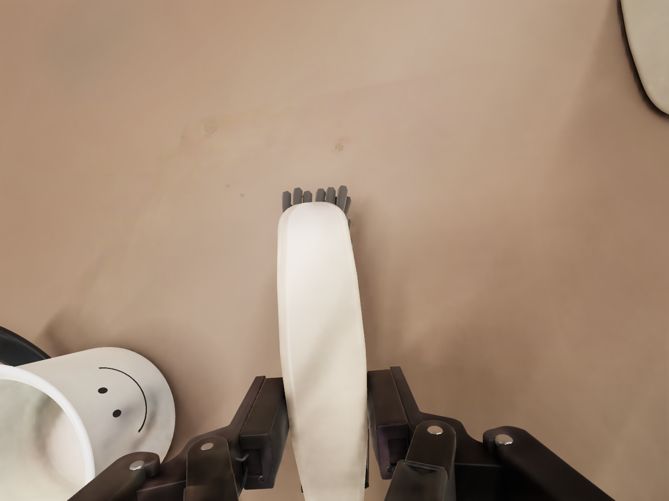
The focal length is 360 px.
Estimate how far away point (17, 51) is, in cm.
25.8
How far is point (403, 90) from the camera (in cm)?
24.8
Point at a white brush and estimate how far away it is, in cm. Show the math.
Pixel: (314, 300)
Endpoints: (279, 347), (364, 342)
Size in the image = sqrt((364 - 279)**2 + (347 - 342)**2) = 85 px
Actual size ~ 3.5 cm
Depth = focal length * actual size / size in the image = 360 * 3.5 / 85 = 14.8 cm
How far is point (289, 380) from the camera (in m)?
0.147
